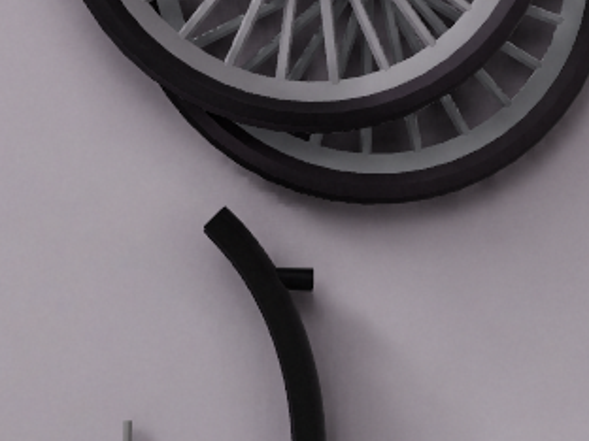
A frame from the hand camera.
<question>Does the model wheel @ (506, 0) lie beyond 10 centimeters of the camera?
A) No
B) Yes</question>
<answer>B) Yes</answer>
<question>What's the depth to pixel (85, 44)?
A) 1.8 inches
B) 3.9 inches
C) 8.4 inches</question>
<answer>C) 8.4 inches</answer>
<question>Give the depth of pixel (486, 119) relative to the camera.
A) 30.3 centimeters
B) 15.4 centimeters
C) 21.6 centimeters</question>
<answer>C) 21.6 centimeters</answer>
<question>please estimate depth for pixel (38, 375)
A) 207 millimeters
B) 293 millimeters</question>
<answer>A) 207 millimeters</answer>
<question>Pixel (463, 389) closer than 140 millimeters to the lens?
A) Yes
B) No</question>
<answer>B) No</answer>
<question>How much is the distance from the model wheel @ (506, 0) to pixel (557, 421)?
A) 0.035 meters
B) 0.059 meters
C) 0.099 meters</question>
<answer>B) 0.059 meters</answer>
